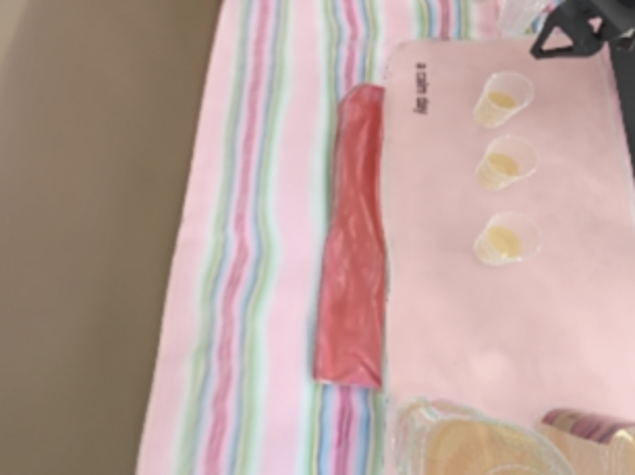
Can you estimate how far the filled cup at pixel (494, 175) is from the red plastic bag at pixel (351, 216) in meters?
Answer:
0.207
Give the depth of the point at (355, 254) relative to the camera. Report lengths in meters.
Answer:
0.625
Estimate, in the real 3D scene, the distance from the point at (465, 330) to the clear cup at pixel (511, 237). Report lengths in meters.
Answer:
0.147
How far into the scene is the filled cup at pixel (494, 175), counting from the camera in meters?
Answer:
0.612
